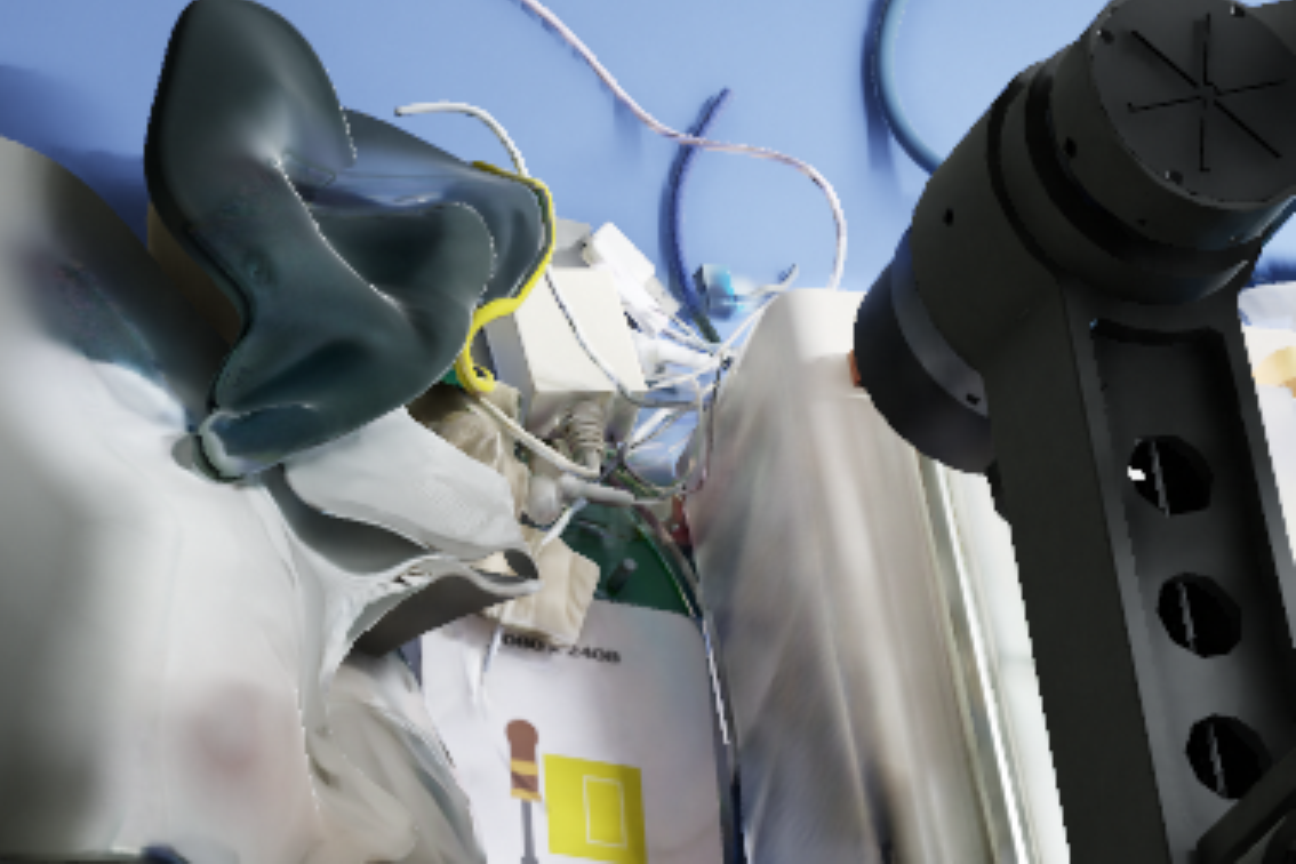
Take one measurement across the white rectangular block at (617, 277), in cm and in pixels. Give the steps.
True size ~ 3.4 cm
Edge pixels: (589, 243), (661, 330)
Size in pixels = sqrt((661 - 589)**2 + (330 - 243)**2) = 113 px
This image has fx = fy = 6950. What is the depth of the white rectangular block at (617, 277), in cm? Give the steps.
Depth = focal length * true size / size in pixels = 6950 * 3.4 / 113 = 209.1 cm
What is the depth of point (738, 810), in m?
1.984
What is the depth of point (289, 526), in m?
1.892
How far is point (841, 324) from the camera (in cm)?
199.5
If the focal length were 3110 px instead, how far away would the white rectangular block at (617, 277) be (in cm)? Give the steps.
Depth = focal length * true size / size in pixels = 3110 * 3.4 / 113 = 93.6 cm
